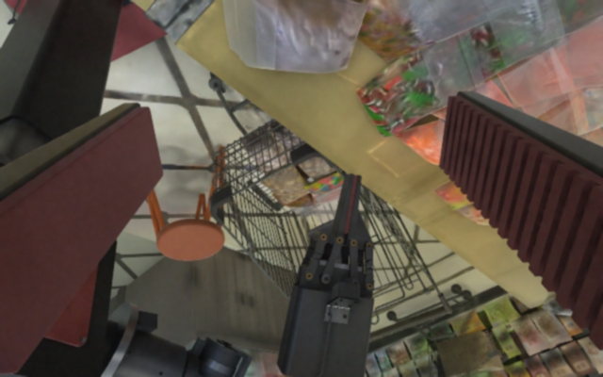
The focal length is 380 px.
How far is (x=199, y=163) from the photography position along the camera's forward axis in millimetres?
1848

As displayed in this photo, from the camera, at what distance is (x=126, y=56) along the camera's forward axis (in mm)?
1376

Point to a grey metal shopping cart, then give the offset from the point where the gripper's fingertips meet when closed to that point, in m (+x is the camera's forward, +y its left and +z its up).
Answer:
(222, 195), offset (0.888, 0.206, -0.039)

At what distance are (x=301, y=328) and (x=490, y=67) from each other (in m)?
0.465

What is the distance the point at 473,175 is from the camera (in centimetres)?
9.3

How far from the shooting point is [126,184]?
9.1 centimetres

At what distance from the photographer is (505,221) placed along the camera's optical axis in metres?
0.079

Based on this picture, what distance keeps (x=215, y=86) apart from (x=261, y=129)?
39.2 cm

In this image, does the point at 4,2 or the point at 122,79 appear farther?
the point at 122,79

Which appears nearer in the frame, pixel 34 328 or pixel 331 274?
pixel 34 328

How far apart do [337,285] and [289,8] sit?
32.0cm

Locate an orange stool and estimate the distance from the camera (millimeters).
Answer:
(171,241), 1547 millimeters

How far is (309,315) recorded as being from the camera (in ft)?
1.380

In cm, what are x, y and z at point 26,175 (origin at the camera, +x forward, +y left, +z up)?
(6.3, 4.5, 0.2)

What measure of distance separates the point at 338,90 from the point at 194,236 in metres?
1.111

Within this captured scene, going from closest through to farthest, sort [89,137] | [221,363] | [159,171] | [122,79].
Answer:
[89,137] → [159,171] → [221,363] → [122,79]

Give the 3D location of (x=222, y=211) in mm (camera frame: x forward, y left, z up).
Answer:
(1097, 225, -66)

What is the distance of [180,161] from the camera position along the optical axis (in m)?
1.815

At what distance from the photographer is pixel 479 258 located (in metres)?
1.247
